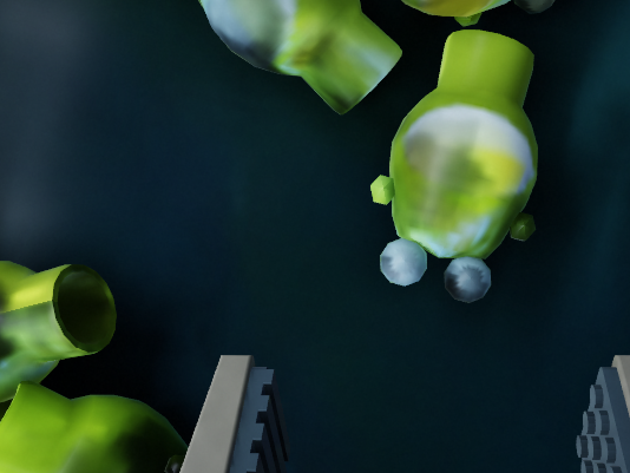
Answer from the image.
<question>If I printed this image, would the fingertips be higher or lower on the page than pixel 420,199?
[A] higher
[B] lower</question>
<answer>[B]</answer>
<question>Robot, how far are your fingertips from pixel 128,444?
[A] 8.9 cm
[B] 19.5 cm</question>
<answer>[A]</answer>
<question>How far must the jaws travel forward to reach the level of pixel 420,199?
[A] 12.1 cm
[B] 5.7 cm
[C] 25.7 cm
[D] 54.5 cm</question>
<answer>[B]</answer>
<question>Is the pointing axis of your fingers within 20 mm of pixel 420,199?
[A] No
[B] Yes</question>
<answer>[B]</answer>
